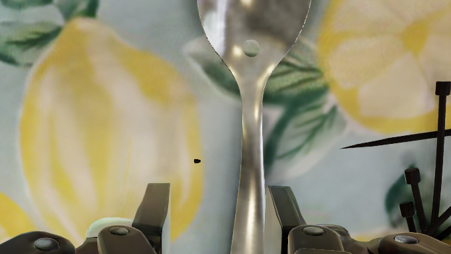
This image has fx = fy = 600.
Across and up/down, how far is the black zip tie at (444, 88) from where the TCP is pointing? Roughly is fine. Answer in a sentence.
The offset is 8 centimeters right and 4 centimeters up.

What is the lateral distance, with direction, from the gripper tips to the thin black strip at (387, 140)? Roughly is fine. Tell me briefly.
About 6 centimeters right.

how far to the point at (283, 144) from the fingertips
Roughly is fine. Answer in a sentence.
The point at (283, 144) is 4 centimeters away.

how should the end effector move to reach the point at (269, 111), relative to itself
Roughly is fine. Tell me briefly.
Looks like 2 centimeters right, 3 centimeters up and 3 centimeters forward.

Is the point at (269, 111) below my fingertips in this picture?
No.

